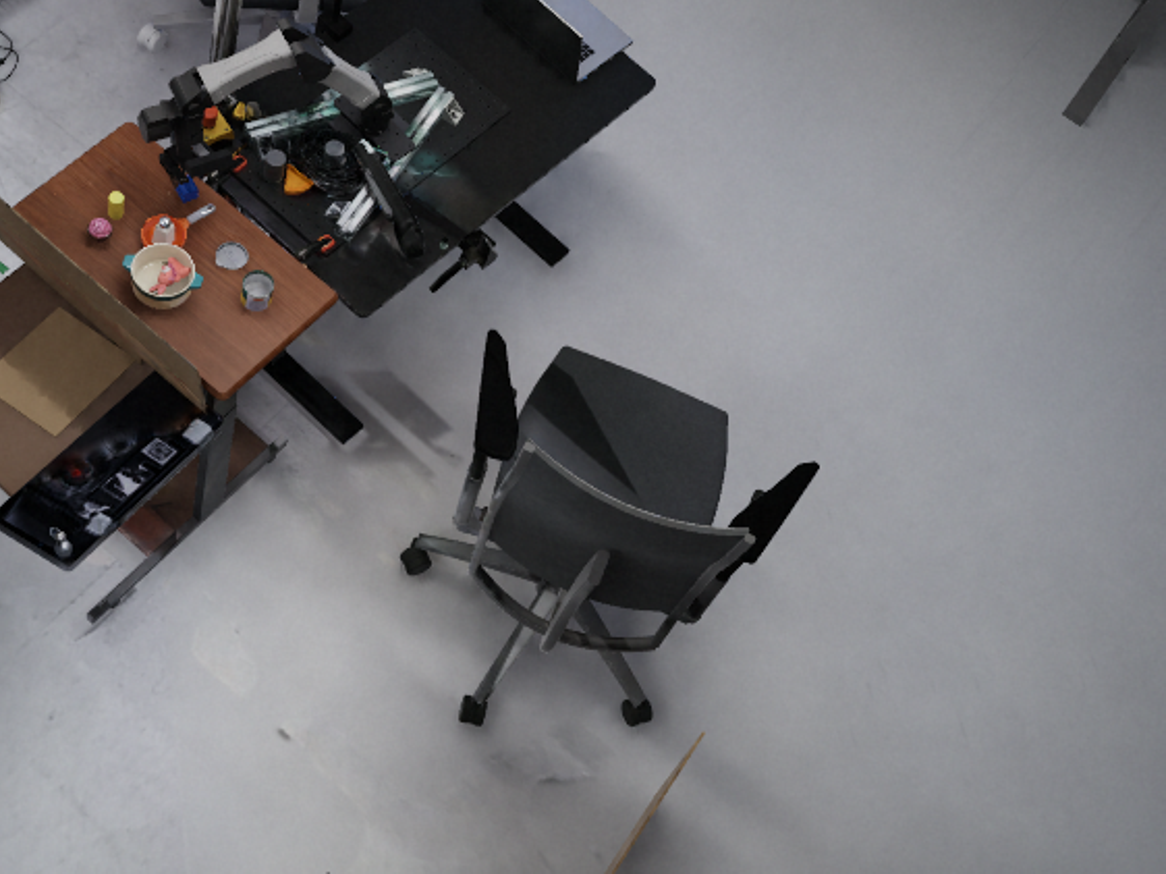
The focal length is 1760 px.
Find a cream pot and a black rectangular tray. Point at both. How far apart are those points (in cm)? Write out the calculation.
Cream pot: at (173, 297), depth ≈ 348.2 cm
Black rectangular tray: at (94, 495), depth ≈ 338.0 cm
Difference in the image plane ≈ 40.6 cm
Depth difference = 348.2 - 338.0 = 10.2 cm
Total distance = sqrt(difference in the image plane^2 + depth difference^2) = sqrt(40.6^2 + 10.2^2) = 41.9 cm
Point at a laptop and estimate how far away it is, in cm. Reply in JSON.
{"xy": [532, 9], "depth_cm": 396.7}
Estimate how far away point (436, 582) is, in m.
4.176
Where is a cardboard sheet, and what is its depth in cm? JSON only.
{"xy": [86, 366], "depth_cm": 356.3}
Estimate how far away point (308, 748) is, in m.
3.921
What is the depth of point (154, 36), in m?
4.701
